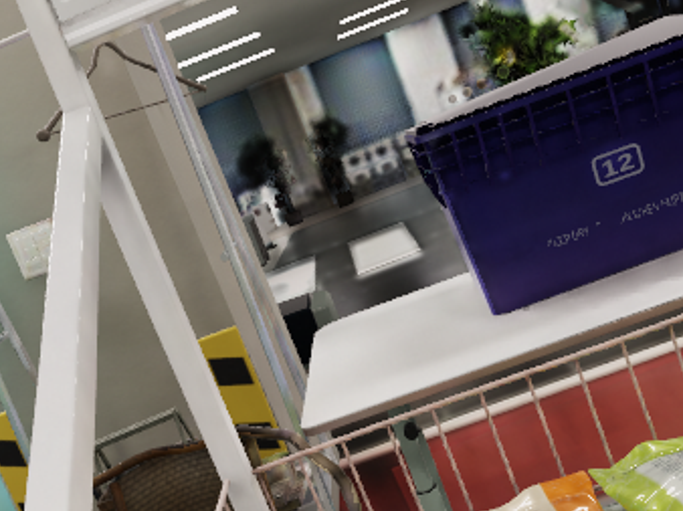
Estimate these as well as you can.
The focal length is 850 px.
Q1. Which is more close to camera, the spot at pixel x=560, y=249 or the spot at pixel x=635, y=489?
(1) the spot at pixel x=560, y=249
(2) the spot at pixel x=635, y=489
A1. (2) the spot at pixel x=635, y=489

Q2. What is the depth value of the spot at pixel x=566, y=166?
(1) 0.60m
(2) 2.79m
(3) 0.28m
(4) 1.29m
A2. (4) 1.29m

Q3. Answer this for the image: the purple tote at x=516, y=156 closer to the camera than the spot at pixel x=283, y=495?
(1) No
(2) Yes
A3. (2) Yes

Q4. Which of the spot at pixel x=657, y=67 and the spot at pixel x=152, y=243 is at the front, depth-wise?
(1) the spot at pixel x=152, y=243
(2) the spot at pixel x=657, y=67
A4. (1) the spot at pixel x=152, y=243

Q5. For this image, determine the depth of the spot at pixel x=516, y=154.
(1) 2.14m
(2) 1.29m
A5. (2) 1.29m

